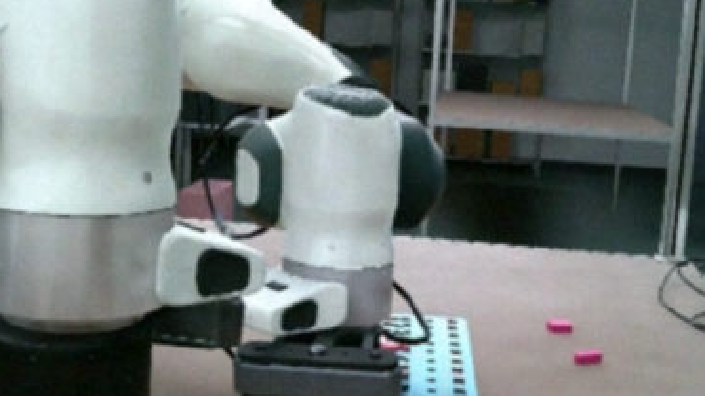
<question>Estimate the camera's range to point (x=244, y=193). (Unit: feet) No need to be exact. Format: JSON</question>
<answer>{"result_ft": 3}</answer>
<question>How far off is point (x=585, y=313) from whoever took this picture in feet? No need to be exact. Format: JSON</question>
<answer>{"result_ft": 5}</answer>
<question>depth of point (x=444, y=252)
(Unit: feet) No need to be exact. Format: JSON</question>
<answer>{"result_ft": 7}</answer>
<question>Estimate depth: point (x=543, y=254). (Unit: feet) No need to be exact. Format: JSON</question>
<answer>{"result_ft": 7}</answer>
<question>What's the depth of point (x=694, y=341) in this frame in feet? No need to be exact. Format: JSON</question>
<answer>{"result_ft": 5}</answer>
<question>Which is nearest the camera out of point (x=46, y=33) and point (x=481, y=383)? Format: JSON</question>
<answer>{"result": "point (x=46, y=33)"}</answer>
